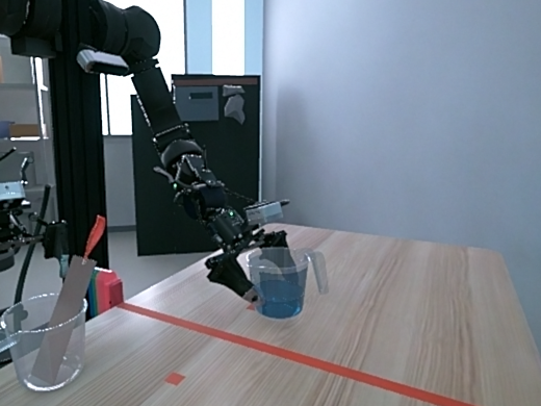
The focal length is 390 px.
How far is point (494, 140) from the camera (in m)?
1.28
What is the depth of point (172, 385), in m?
0.47
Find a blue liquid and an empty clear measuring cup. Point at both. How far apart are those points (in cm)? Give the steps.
Blue liquid: at (282, 278), depth ≈ 54.2 cm
Empty clear measuring cup: at (52, 365), depth ≈ 44.1 cm
Gap in the image plane ≈ 28.4 cm
Depth gap = 54.2 - 44.1 = 10.1 cm
Distance = sqrt(gap in the image plane^2 + depth gap^2) = sqrt(28.4^2 + 10.1^2) = 30.1 cm
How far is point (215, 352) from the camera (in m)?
0.53
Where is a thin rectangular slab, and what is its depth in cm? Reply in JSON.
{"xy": [72, 281], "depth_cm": 50.4}
